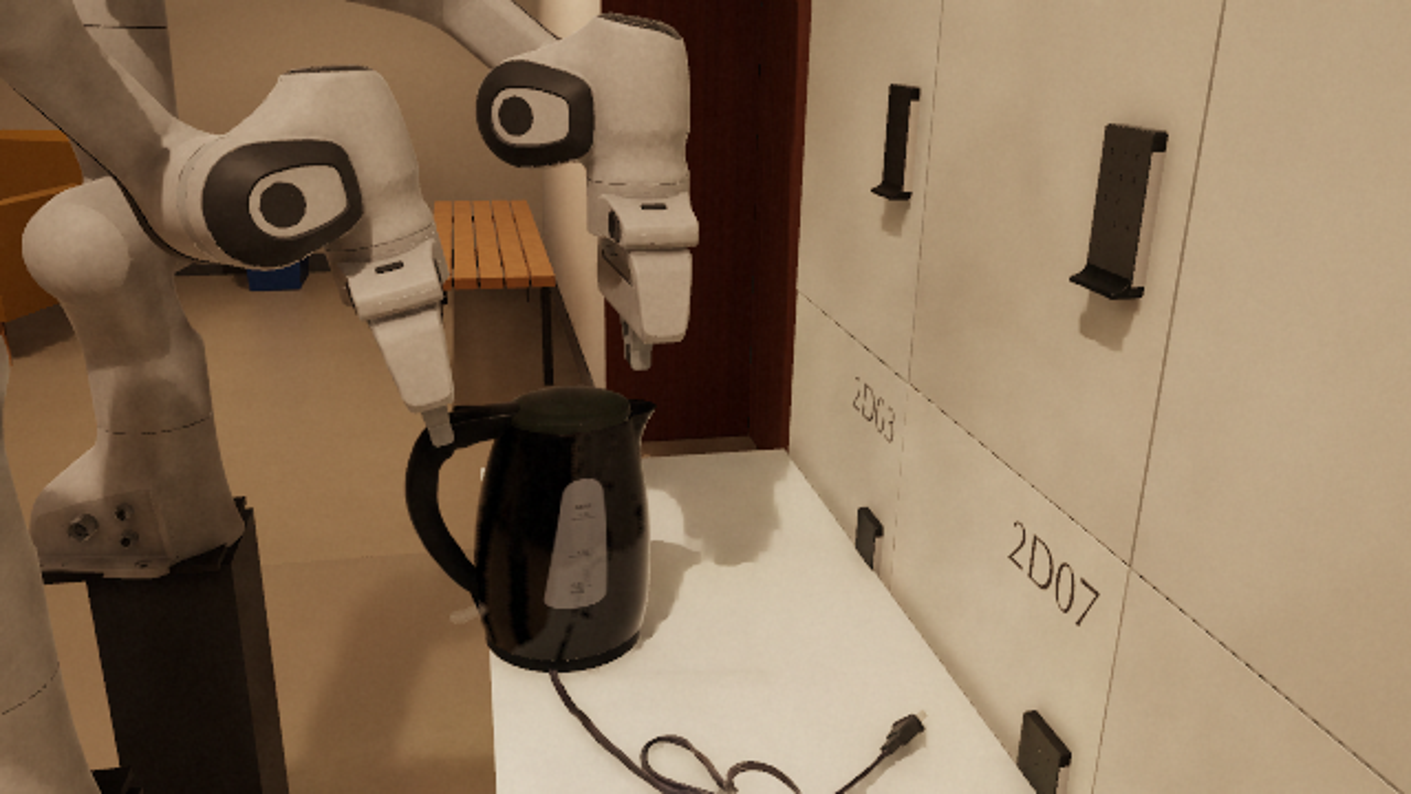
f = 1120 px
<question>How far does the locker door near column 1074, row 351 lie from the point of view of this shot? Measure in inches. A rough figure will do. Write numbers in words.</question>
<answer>Thirty-one inches.</answer>
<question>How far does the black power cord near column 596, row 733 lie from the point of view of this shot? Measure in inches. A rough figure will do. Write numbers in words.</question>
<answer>Thirty-five inches.</answer>
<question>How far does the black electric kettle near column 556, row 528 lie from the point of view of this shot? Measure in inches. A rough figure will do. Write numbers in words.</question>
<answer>Thirty-seven inches.</answer>
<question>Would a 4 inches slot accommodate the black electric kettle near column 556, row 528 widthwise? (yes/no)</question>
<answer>No.</answer>
